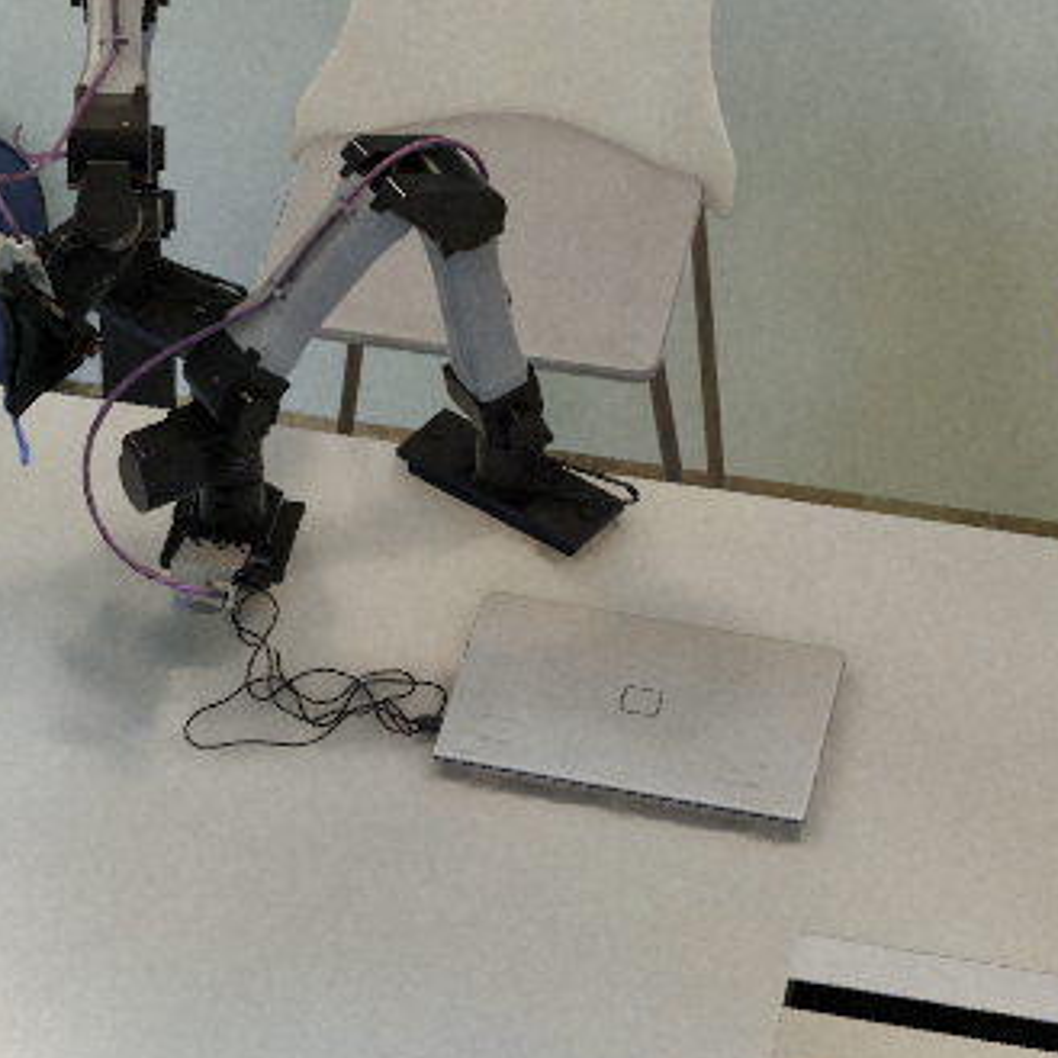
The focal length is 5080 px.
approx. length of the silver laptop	0.3 m
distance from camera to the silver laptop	4.5 m
